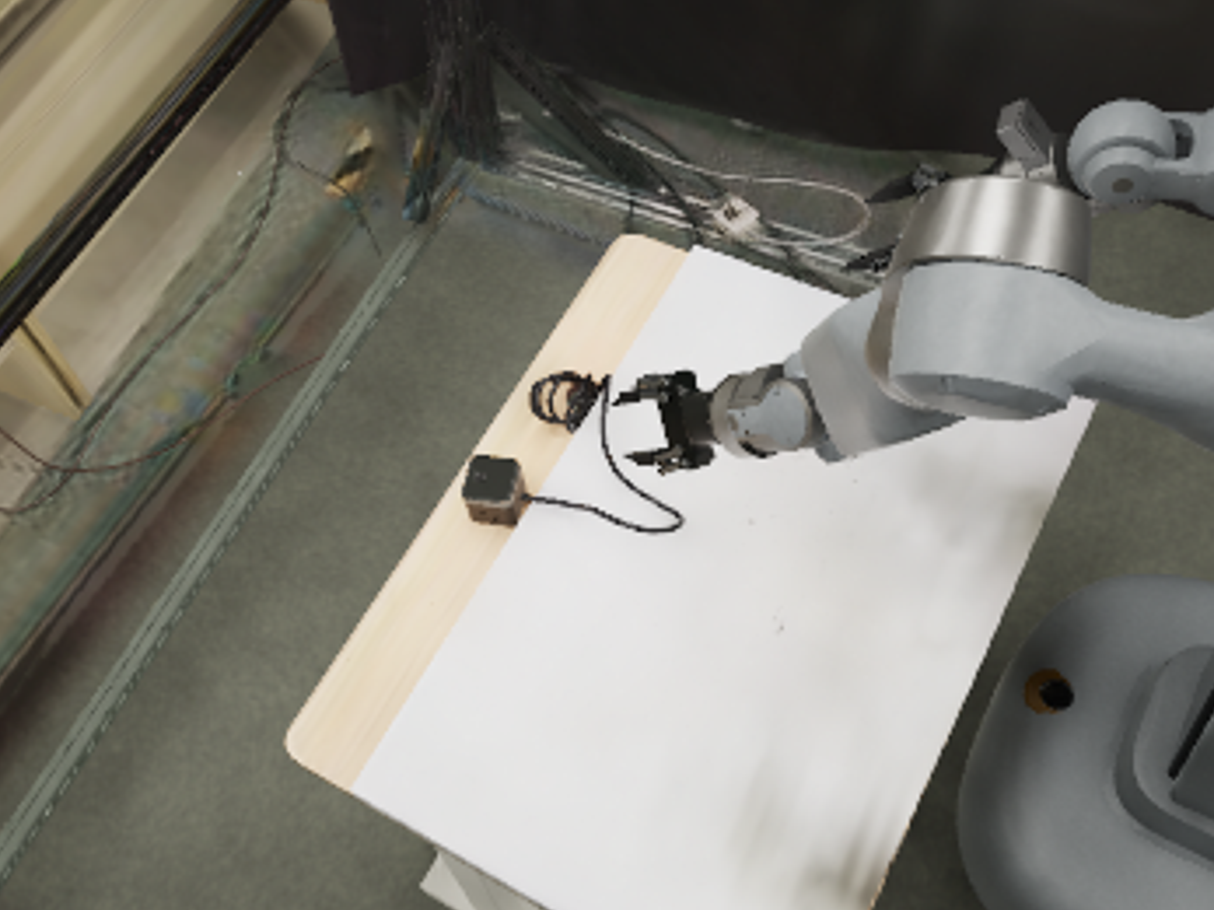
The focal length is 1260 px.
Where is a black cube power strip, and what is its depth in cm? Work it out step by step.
Location: (502, 481)
Endpoints: (496, 455), (496, 525)
Apparent size = 525 - 455 = 70 px
Real size: about 7.8 cm
Depth = focal length * real size / apparent size = 1260 * 7.8 / 70 = 140.4 cm
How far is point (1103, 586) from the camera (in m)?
1.723
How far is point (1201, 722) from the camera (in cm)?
136.0
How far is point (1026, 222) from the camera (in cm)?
60.4
